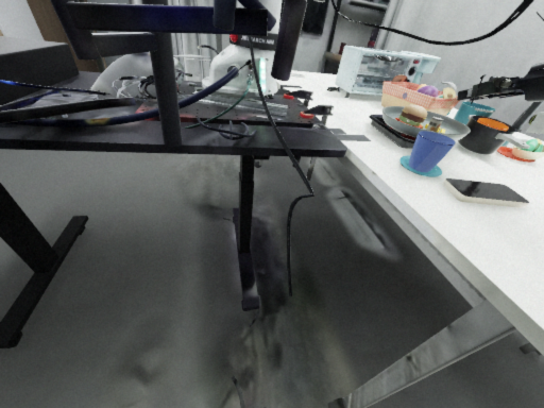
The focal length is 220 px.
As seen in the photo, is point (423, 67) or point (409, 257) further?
point (409, 257)

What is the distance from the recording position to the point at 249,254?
110.8cm

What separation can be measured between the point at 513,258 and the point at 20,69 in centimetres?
110.0

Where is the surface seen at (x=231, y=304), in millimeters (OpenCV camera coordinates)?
(-182, 447, 989)

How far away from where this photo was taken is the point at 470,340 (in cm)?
34.3

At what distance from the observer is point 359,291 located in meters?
1.107

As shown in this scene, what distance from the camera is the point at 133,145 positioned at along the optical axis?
43.7 cm

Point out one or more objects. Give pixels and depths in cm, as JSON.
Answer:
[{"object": "light blue toaster oven", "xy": [369, 74], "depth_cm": 103.1}, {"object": "pot", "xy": [481, 140], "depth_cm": 66.2}, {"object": "black smartphone", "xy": [481, 194], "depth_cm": 46.3}, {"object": "small teal plate", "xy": [431, 173], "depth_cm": 54.1}, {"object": "blue cup", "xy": [424, 156], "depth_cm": 51.5}, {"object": "black portable stove", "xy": [377, 123], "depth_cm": 76.0}]

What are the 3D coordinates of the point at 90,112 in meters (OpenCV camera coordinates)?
(-0.434, -0.220, 0.532)

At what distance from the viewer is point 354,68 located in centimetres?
101.7

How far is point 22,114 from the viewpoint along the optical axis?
0.371 metres

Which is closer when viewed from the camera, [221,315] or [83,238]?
[221,315]

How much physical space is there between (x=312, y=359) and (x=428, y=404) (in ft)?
1.377

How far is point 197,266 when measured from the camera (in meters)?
1.120

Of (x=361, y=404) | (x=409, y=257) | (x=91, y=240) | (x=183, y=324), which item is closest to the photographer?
(x=361, y=404)

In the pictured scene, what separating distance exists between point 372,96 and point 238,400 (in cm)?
148.5

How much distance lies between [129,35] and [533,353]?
172.5cm

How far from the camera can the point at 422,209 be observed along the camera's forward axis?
16.74 inches
